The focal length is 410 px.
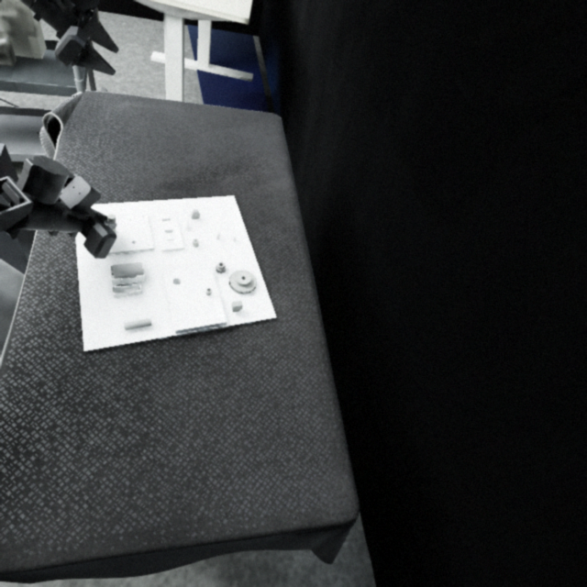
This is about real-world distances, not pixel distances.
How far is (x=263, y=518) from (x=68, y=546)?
291 millimetres

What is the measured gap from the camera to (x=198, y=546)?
648 millimetres

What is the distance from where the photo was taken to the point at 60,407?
2.343 feet

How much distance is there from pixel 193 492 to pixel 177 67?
5.987 ft

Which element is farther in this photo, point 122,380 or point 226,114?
point 226,114

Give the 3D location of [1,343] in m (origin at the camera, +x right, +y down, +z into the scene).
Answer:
(-0.744, 0.127, 1.054)

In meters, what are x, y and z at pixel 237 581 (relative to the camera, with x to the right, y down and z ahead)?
(-0.174, 0.890, 1.276)

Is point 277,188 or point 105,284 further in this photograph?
point 277,188

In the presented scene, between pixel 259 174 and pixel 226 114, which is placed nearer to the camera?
pixel 259 174

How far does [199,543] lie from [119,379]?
1.028ft

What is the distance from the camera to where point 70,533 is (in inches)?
24.28

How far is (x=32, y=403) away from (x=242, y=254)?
513mm

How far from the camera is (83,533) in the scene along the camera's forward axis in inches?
24.41

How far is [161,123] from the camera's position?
120.8 centimetres

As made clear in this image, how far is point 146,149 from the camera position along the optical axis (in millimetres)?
1132

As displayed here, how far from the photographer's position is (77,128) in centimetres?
111.7

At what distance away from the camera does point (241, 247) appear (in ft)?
3.283
